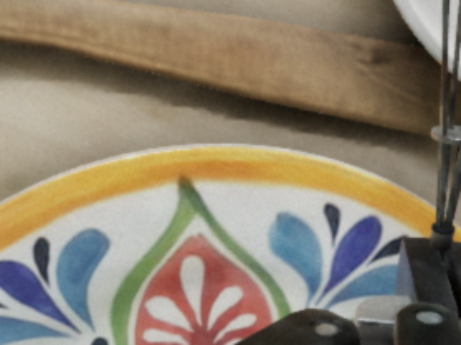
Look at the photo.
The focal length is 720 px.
**Question:** What's the camera's distance to the wooden spoon at pixel (238, 51)? Roughly is fine.
**Answer:** 8 inches.

**Question:** The wooden spoon at pixel (238, 51) sits on which side of the fingers, left or right?
**Answer:** Easy: left.

**Question:** Am I supposed to move up or down in my camera frame to point at the wooden spoon at pixel (238, 51)?
**Answer:** Up, as the camera sees it.

